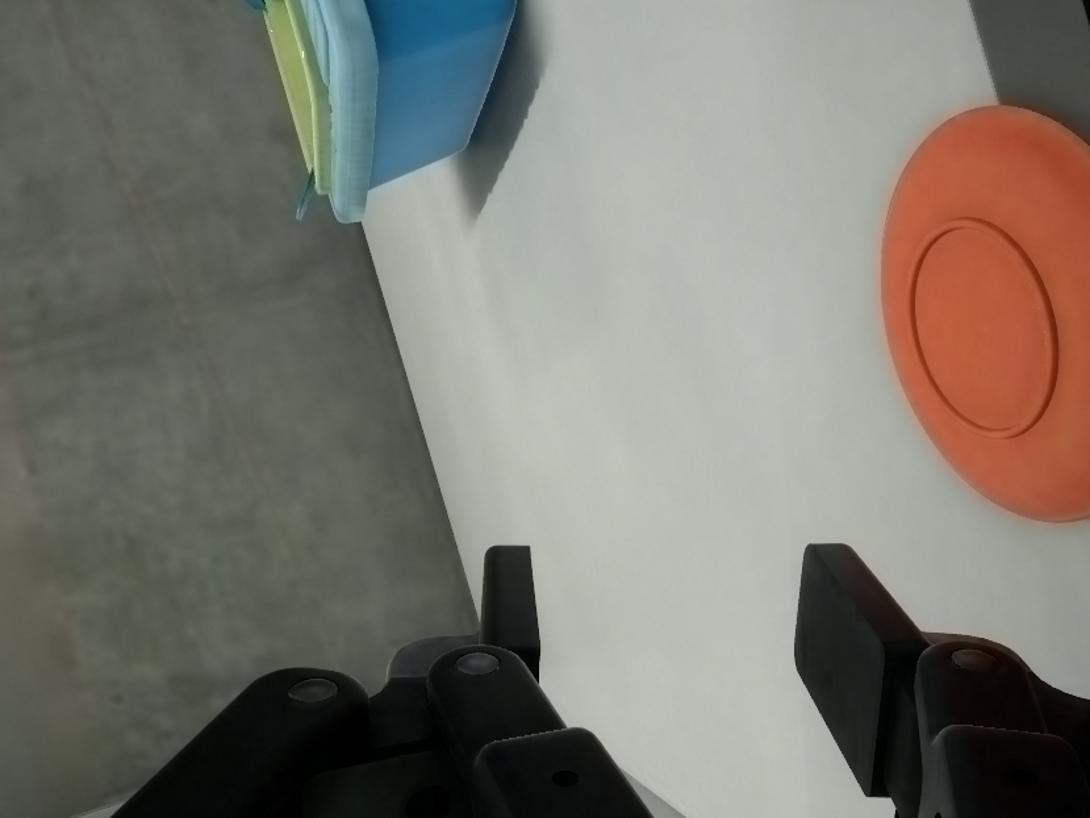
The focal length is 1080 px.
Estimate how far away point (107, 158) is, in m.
1.390
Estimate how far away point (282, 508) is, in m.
1.413
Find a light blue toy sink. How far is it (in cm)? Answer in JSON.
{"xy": [339, 37], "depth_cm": 48.5}
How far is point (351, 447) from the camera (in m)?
1.430
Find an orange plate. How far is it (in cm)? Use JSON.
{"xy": [1023, 370], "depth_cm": 24.1}
